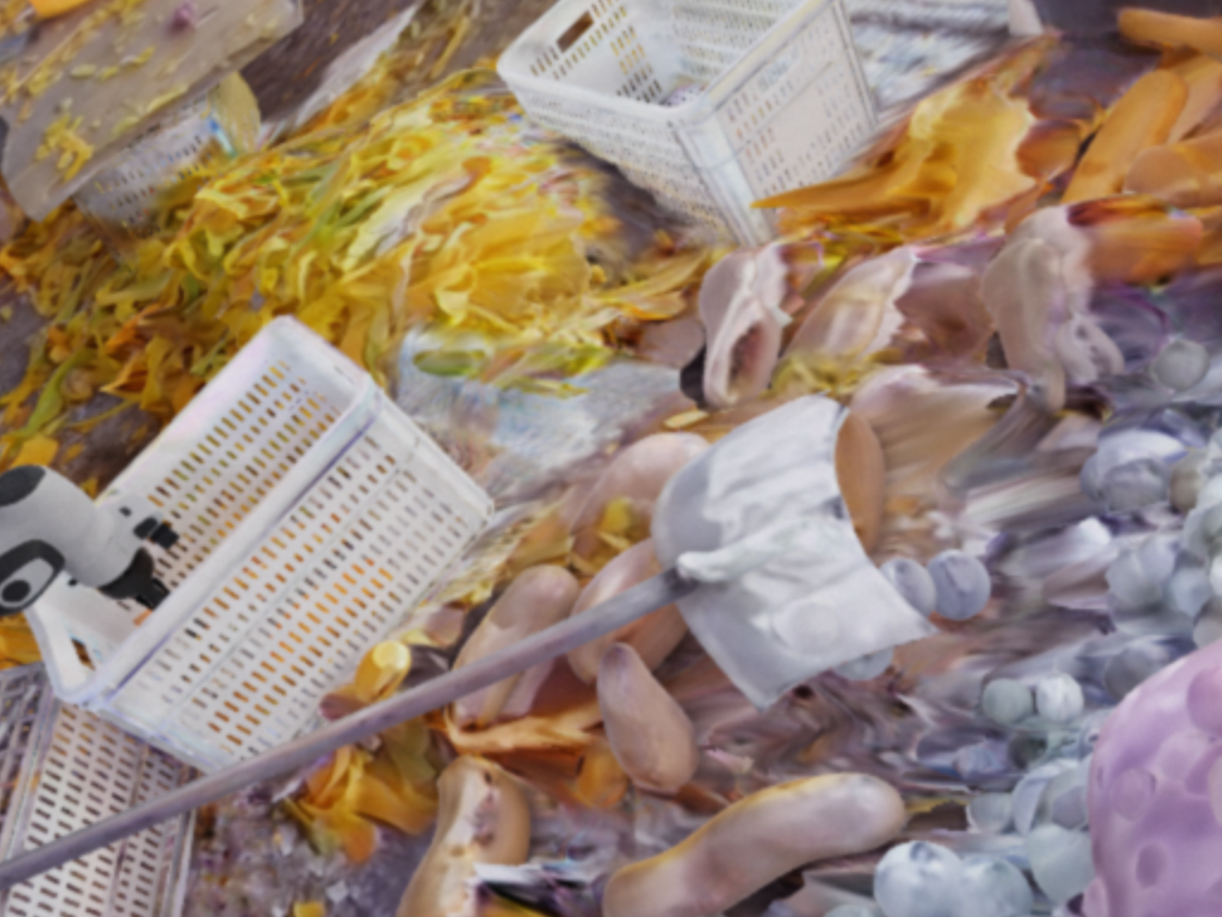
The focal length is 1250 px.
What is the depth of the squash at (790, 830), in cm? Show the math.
Physical span ≈ 33.8 cm
Opposite edges: (604, 915), (891, 785)
Apparent span = √((891 − 604)² + (915 − 785)²) = 315 px
Distance = focal length × physical span / apparent span = 1250 × 33.8 / 315 = 134.1 cm
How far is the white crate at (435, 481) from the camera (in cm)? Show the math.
Physical span ≈ 50.6 cm
Opposite edges: (107, 720), (393, 401)
Apparent span = √((393 − 107)² + (720 − 401)²) = 428 px
Distance = focal length × physical span / apparent span = 1250 × 50.6 / 428 = 147.8 cm
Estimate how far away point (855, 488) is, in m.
1.58
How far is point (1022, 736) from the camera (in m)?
1.39
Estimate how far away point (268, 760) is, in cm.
137.1
